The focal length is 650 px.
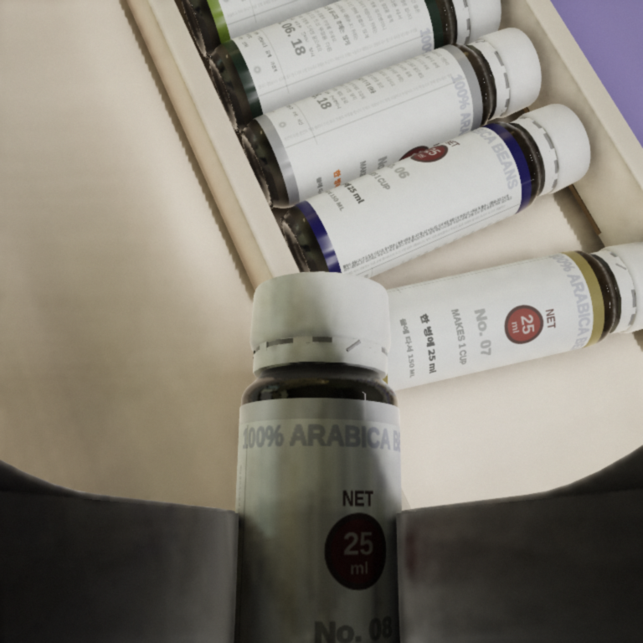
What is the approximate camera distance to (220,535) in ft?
0.246

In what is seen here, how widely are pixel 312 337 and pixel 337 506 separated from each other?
23mm

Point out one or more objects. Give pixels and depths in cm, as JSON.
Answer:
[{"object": "white bottle", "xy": [330, 424], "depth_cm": 8.6}]

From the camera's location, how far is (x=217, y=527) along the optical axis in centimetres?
7.3

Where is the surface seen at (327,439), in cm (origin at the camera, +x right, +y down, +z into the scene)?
(0.1, 1.6, 8.6)

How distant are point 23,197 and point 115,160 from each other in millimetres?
27

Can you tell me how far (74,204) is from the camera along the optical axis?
0.176 metres

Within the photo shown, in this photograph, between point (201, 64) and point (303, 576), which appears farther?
point (201, 64)

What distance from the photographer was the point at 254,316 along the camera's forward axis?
98 millimetres

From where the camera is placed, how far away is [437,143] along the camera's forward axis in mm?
170

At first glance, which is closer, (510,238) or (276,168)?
(276,168)

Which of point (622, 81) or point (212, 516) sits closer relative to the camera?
point (212, 516)

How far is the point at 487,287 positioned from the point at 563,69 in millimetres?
62

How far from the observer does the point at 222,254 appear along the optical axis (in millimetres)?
174

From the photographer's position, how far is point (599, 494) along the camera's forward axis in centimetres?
2.9

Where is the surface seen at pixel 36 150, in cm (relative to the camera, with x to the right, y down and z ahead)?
(-7.9, -4.8, 18.0)

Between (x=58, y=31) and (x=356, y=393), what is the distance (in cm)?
16.1

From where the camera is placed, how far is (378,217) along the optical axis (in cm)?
15.2
